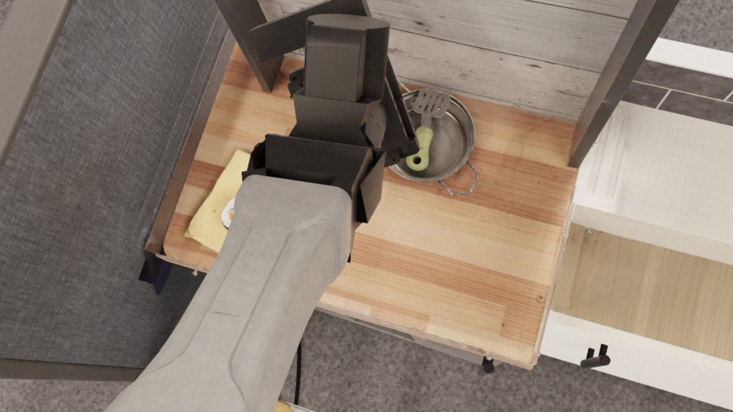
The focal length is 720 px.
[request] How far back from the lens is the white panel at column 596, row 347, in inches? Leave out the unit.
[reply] 35.2
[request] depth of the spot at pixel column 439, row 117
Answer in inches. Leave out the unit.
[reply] 28.1
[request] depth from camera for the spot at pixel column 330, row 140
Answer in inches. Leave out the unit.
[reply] 18.8
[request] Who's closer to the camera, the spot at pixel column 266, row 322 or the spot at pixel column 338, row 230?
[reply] spot at pixel column 266, row 322
